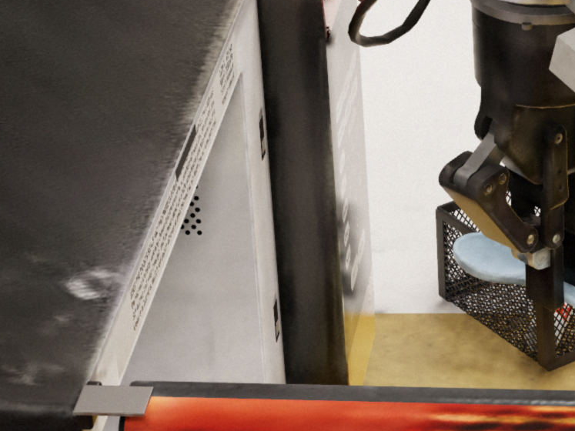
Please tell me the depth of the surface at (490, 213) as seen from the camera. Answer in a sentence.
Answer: From the lens, the surface at (490, 213) is about 1.4 m away.
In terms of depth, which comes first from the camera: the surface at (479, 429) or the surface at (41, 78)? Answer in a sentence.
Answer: Checking the surface at (479, 429) against the surface at (41, 78), the one with less depth is the surface at (479, 429).
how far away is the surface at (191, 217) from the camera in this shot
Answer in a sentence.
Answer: The camera is separated from the surface at (191, 217) by 1.3 m.
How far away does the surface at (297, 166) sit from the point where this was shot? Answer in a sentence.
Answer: The z-distance from the camera to the surface at (297, 166) is 1.4 m.
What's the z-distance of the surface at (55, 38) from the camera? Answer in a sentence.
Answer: In this image, the depth of the surface at (55, 38) is roughly 1.3 m.
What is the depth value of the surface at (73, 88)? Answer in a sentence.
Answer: Along the camera's viewing axis, the surface at (73, 88) is 1.2 m out.
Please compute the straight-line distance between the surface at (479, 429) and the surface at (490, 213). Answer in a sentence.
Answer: The direct distance between the surface at (479, 429) and the surface at (490, 213) works out to 0.4 m.
